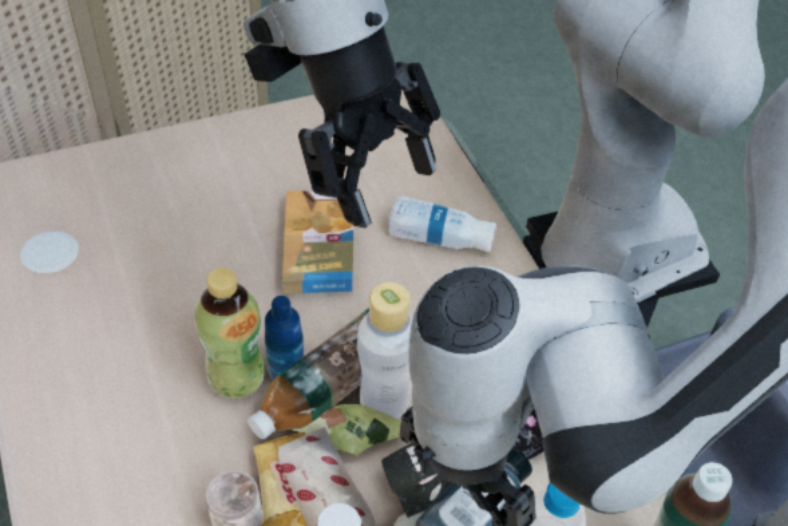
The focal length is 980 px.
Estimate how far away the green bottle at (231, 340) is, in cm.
106.9
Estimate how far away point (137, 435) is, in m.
1.118
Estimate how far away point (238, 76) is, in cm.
210.4
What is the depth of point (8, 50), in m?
1.503
